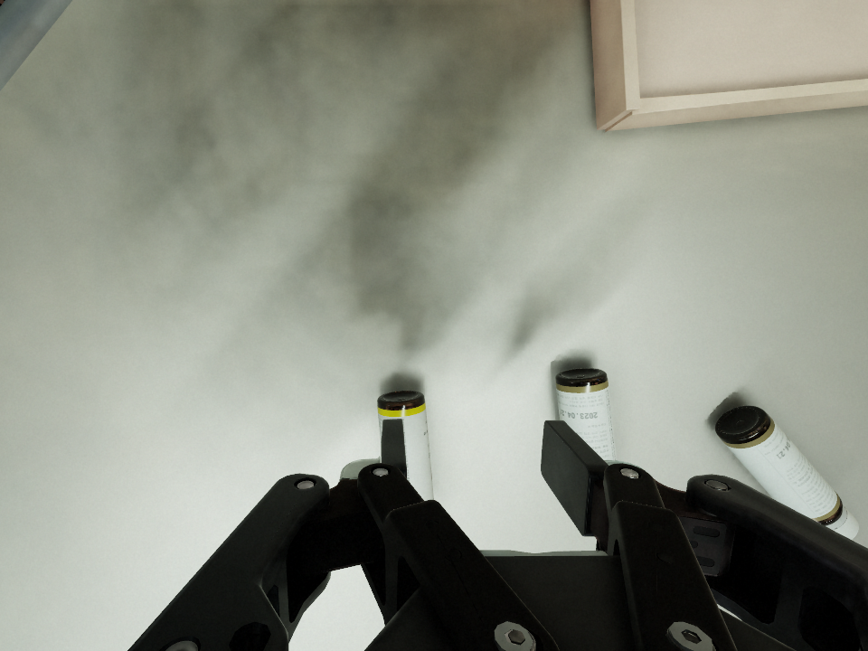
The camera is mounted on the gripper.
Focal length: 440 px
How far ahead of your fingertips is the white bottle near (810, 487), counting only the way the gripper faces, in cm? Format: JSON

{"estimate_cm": 3.8}

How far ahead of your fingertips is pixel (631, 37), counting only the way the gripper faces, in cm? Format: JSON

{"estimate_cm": 5.1}

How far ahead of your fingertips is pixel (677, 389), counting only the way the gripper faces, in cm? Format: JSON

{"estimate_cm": 6.5}

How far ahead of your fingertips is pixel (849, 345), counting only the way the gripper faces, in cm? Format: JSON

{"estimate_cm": 6.8}

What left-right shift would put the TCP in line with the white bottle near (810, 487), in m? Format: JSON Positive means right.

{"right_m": 0.174}

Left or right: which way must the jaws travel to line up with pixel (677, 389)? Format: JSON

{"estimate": "right"}

